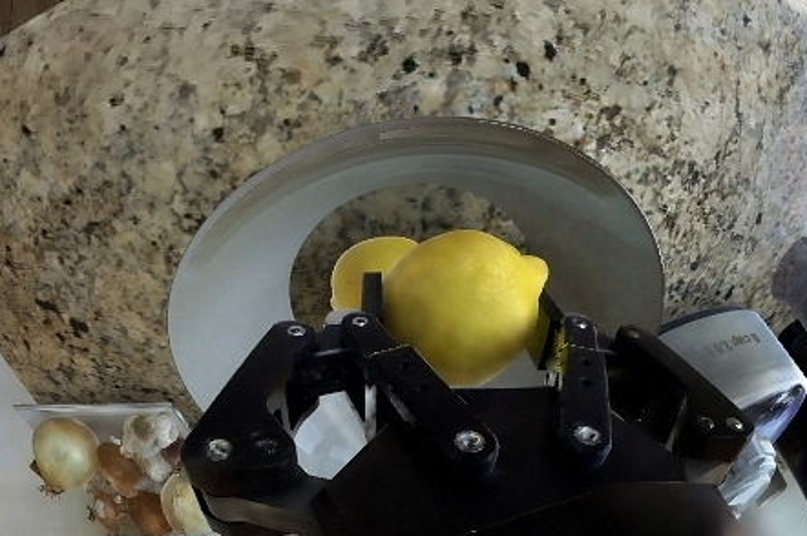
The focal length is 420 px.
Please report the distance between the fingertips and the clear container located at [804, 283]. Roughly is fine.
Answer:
42 cm
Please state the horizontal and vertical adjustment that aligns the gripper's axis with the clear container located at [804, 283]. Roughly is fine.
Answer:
right 41 cm and down 4 cm
